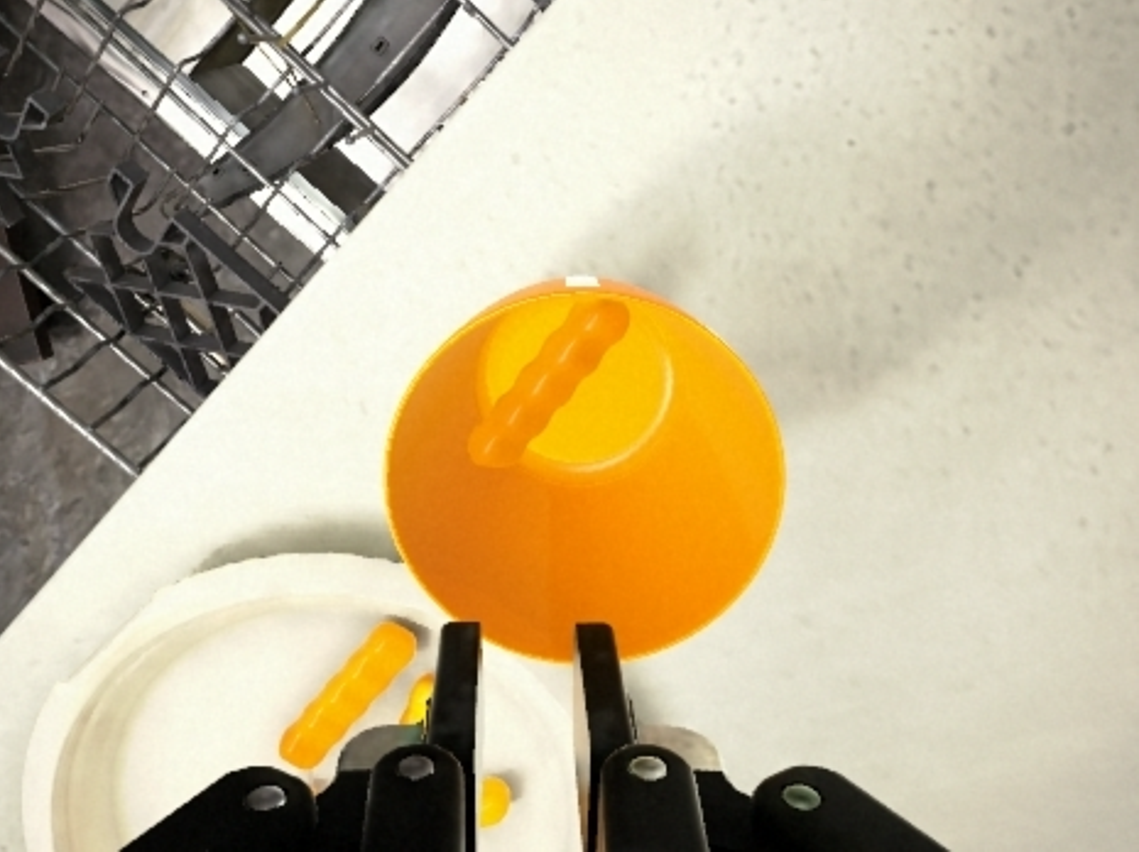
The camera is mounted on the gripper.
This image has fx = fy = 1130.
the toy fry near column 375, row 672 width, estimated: 1.3 cm
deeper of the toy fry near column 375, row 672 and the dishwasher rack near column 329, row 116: The dishwasher rack
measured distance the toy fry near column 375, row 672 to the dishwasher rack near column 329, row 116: 36.6 cm
